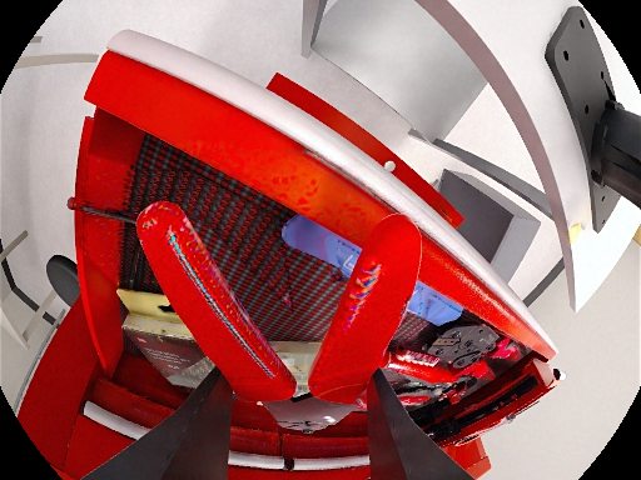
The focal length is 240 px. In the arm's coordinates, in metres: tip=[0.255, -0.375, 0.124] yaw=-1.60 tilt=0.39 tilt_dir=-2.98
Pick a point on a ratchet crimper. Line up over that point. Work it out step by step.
Ratchet crimper: at (445, 344)
Spot straight below the gripper: (298, 282)
Gap right in the image ~ 0.098 m
Gap up in the image ~ -0.060 m
Image right, in the arm's axes = (cos(yaw), sin(yaw)) = (cos(-1.60), sin(-1.60)) = (-0.029, -1.000)
Image up, in the arm's axes = (-sin(yaw), cos(yaw)) = (1.000, -0.029)
Move = gap right * image right + gap up * image up = 0.098 * (-0.029, -1.000) + (-0.060) * (1.000, -0.029) = (-0.063, -0.096) m
Target = tip + move = (0.255, -0.375) + (-0.063, -0.096) = (0.192, -0.471) m
Distance to move = sqrt((-0.063)**2 + (-0.096)**2) = 0.115 m
Lined up already (within 0.02 m)? 0.115 >= 0.02, so no
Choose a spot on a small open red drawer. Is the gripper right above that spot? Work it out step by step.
Small open red drawer: at (522, 393)
Spot straight below the gripper: (298, 282)
Gap right in the image ~ 0.211 m
Gap up in the image ~ -0.132 m
Image right, in the arm's axes = (cos(yaw), sin(yaw)) = (cos(-1.60), sin(-1.60)) = (-0.029, -1.000)
Image up, in the arm's axes = (-sin(yaw), cos(yaw)) = (1.000, -0.029)
Move = gap right * image right + gap up * image up = 0.211 * (-0.029, -1.000) + (-0.132) * (1.000, -0.029) = (-0.138, -0.207) m
Target = tip + move = (0.255, -0.375) + (-0.138, -0.207) = (0.117, -0.582) m
Distance to move = sqrt((-0.138)**2 + (-0.207)**2) = 0.249 m
Lined up (within 0.02 m)? 0.249 >= 0.02, so no
